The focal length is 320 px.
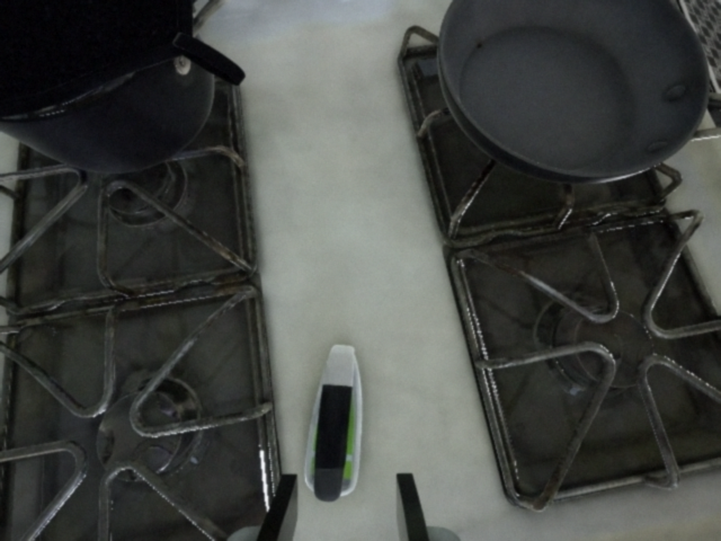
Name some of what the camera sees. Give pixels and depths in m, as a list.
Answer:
- black saucepan [153, 96]: 0.213 m
- burner grate [250, 268]: 0.282 m
- white green brush [336, 443]: 0.199 m

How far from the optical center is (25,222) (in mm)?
300

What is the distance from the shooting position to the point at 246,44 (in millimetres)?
351

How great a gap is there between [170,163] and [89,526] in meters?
0.328

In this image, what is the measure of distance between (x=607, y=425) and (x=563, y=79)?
0.311 meters

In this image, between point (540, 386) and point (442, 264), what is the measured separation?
5.52 inches

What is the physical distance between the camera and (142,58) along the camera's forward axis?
0.176 meters

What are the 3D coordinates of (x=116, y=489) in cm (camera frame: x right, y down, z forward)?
(-20.5, 18.4, 26.9)

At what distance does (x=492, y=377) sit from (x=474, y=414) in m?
0.041

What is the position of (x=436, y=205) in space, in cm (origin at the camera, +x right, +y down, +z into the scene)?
(7.1, -6.1, 30.0)

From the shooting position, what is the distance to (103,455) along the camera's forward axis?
9.70 inches

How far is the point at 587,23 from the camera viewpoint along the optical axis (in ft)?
0.963

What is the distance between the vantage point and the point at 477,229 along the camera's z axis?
0.991 feet

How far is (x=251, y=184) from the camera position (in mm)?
314

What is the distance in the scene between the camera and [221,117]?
0.351 metres

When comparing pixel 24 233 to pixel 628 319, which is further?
pixel 24 233

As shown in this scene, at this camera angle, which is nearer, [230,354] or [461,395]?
[461,395]

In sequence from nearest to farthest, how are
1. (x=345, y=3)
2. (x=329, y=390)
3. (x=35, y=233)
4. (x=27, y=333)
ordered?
1. (x=329, y=390)
2. (x=35, y=233)
3. (x=27, y=333)
4. (x=345, y=3)
